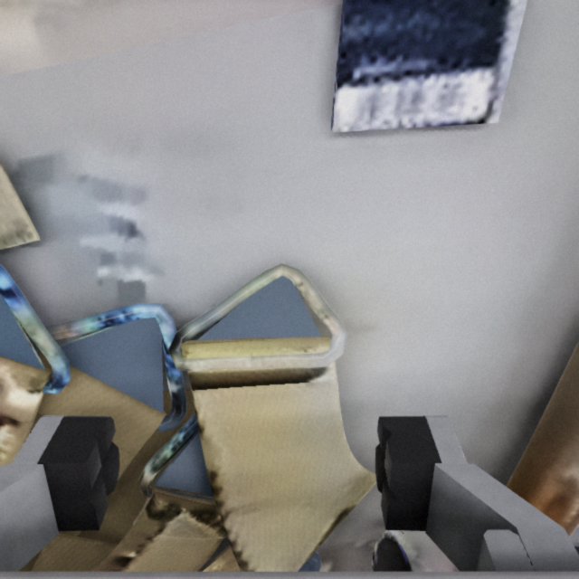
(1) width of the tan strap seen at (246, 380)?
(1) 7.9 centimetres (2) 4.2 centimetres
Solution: (2) 4.2 centimetres
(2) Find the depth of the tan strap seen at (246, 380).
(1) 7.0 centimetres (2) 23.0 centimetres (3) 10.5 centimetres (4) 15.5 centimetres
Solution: (4) 15.5 centimetres
